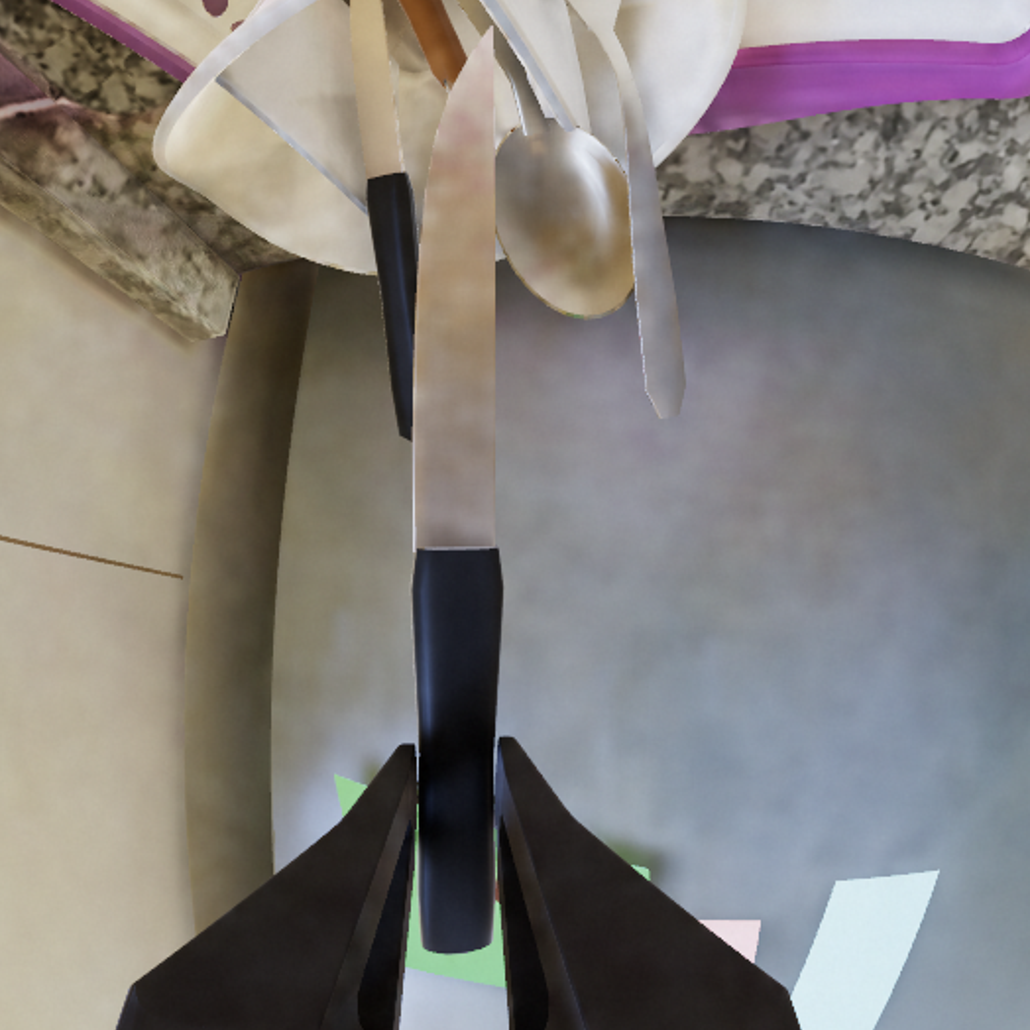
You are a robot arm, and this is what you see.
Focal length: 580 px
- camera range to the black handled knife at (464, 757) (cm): 10.2
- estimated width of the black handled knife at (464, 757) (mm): 14
